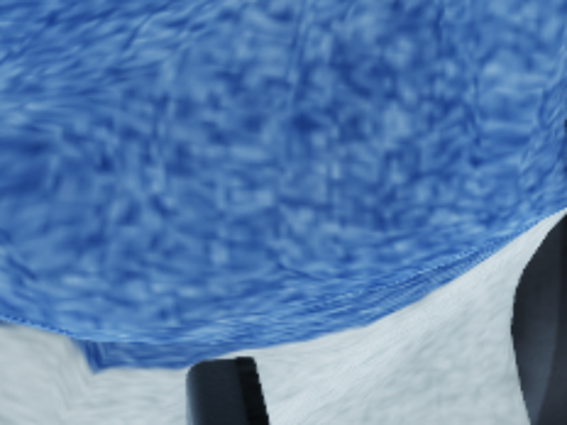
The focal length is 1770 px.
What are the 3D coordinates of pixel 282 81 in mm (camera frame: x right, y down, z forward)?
(0, -13, 175)

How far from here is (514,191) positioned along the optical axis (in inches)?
7.35

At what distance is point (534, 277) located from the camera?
8.33 inches

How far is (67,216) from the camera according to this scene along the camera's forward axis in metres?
0.173

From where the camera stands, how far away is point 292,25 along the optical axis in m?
0.173

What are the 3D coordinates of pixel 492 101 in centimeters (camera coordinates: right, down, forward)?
(2.1, -1.1, 18.2)

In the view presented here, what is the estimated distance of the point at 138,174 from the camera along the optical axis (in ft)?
0.572

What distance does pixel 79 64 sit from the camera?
0.555ft

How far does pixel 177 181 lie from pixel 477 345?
46 mm

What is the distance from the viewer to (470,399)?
20.5 cm

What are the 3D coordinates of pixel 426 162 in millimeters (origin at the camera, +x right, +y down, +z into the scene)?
(14, -5, 183)

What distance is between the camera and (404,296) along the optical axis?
0.624ft

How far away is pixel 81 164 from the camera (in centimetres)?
17.2

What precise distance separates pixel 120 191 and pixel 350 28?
2.8 centimetres
